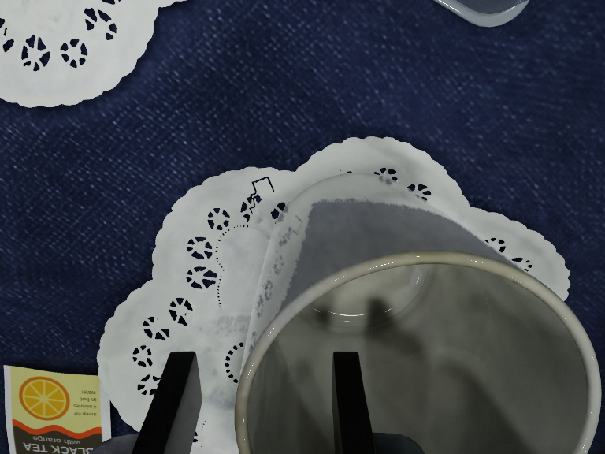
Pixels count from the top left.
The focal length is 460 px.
* **the surface at (5, 382) range from camera:** 9.6 inches
* **line length the surface at (291, 272) to the surface at (424, 336):** 4.2 inches
* **distance camera to the surface at (62, 124):** 8.2 inches
* **nearer to lens (the surface at (291, 272) / the surface at (510, 414)):** The surface at (291, 272)
* **depth difference (the surface at (545, 256) farther than the surface at (292, 388)):** 2.1 inches
* **the surface at (424, 336) distance from viewpoint:** 8.0 inches
* **estimated 3D distance, the surface at (510, 414) to the surface at (545, 256):** 4.1 inches
